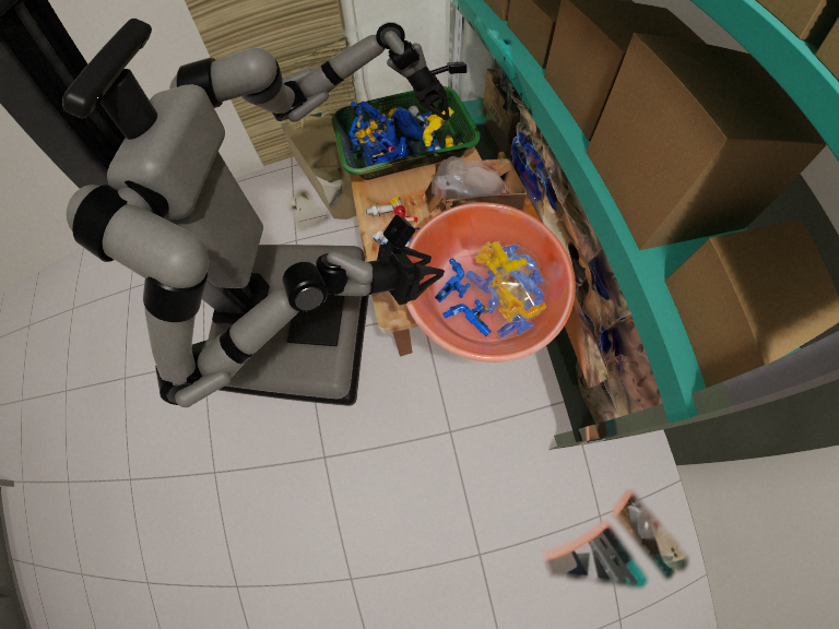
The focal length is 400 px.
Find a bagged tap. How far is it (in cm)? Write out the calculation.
Location: (505, 301)
Endpoints: (492, 305), (539, 299)
Span in the image = √((539 - 492)² + (305 - 299)²) = 47 px
Actual span ≈ 10.4 cm
Distance = focal length · actual span / span in the image = 400 · 10.4 / 47 = 88.5 cm
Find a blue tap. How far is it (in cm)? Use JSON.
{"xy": [474, 313], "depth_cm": 87.8}
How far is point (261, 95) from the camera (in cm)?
59.0
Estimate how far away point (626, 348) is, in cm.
74.7
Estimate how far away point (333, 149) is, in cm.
134.8
